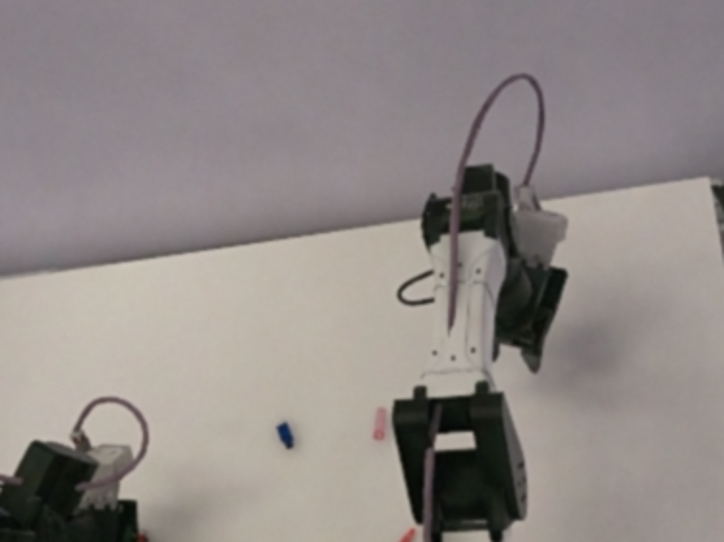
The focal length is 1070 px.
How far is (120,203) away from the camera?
4.977 feet

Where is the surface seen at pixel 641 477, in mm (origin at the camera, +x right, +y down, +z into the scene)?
(304, 224, 1137)

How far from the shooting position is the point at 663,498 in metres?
1.114

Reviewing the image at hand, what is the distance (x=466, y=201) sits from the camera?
99.0 cm

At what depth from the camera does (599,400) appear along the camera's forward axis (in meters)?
1.212

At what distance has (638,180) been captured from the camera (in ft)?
4.596

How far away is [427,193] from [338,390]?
30.5 cm

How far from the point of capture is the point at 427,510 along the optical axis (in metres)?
0.843

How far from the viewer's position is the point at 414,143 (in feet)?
4.533

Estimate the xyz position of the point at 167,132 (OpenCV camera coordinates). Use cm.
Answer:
(-24.7, -17.6, 140.1)

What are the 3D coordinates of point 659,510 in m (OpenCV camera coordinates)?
(0.316, 0.254, 1.108)

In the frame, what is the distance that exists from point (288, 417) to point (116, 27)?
50.1cm

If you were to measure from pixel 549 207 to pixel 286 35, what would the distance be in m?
0.412

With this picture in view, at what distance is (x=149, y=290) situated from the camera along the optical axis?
1537 millimetres

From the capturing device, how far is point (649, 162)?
1.374 m
